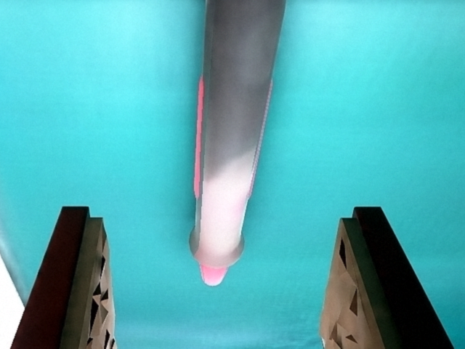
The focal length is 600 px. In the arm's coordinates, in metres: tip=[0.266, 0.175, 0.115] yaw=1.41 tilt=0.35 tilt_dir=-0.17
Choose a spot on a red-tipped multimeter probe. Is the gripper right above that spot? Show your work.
Red-tipped multimeter probe: pixel (224, 129)
Spot straight below the gripper: (214, 106)
Gap right in the picture ≈ 0.002 m
Gap up in the picture ≈ -0.005 m
Picture right, in the arm's axes = (cos(yaw), sin(yaw)) = (cos(1.41), sin(1.41)) = (0.160, 0.987)
Picture up, in the arm's axes = (-sin(yaw), cos(yaw)) = (-0.987, 0.160)
Move = gap right × picture right + gap up × picture up = 0.002 × (0.160, 0.987) + (-0.005) × (-0.987, 0.160) = (0.005, 0.001) m
Target = tip + move = (0.266, 0.175) + (0.005, 0.001) = (0.271, 0.176) m
Length of the move = √(0.005² + 0.001²) = 0.005 m
Lined up (within 0.02 m)? 0.005 < 0.02, so yes
